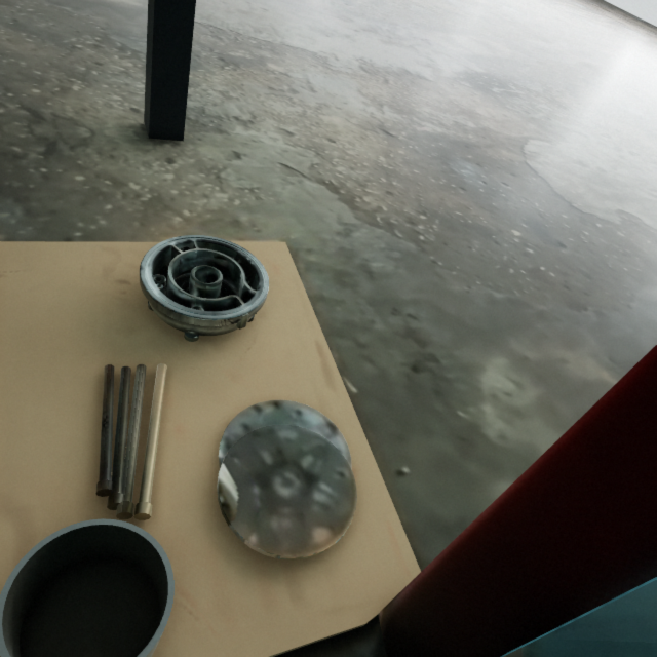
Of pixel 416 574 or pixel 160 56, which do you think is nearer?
pixel 416 574

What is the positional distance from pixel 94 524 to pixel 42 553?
0.027 metres

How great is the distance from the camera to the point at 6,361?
0.373 meters

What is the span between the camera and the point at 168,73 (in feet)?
1.944

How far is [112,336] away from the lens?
0.413 metres

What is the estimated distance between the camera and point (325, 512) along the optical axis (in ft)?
1.144

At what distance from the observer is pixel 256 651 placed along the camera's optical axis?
29.0 centimetres

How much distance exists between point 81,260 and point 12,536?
0.247m

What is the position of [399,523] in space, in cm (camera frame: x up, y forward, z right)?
(-13.8, 36.8, 5.1)

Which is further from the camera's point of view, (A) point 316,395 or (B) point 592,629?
(A) point 316,395

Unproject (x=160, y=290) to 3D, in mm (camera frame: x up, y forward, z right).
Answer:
(31, 421, -136)

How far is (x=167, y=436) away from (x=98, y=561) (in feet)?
0.299

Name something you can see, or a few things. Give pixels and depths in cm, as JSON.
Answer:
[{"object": "silver round housing cover", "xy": [180, 279], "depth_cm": 46.4}, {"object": "long metal bolts", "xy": [122, 495], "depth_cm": 32.1}]

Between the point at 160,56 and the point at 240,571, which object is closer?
the point at 240,571

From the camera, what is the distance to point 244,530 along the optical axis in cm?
32.6

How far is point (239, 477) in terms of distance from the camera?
349 mm

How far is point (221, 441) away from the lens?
1.213ft
